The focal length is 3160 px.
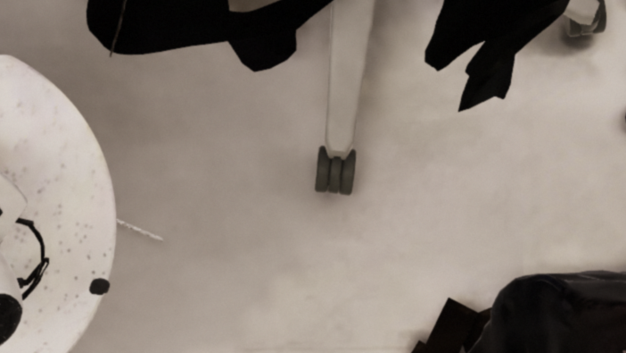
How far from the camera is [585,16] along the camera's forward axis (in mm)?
4010

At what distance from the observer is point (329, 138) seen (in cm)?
393.8

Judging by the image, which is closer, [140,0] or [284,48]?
[140,0]

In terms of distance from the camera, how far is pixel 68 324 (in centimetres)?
336.4

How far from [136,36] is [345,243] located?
0.538m

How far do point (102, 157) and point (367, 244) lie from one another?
66.5 cm

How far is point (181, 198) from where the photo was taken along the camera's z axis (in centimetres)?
401.0

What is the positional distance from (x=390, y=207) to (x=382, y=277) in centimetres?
9.3

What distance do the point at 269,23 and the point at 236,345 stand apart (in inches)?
18.35

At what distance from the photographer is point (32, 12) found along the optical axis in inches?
160.31

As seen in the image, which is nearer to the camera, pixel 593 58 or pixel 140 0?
pixel 140 0

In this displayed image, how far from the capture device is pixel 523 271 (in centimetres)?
401.0

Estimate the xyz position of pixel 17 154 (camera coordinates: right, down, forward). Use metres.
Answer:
(-0.320, -0.024, 3.418)

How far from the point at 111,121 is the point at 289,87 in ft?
0.763

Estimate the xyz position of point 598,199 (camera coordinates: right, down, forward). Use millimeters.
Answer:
(366, 30, 4046)

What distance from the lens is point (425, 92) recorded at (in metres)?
4.074

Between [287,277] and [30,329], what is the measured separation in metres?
0.683

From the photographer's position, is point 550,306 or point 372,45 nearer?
point 550,306

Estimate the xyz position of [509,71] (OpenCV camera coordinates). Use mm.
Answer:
(229, -123, 3683)

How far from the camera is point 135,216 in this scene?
3.999m

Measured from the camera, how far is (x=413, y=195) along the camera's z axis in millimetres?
4031
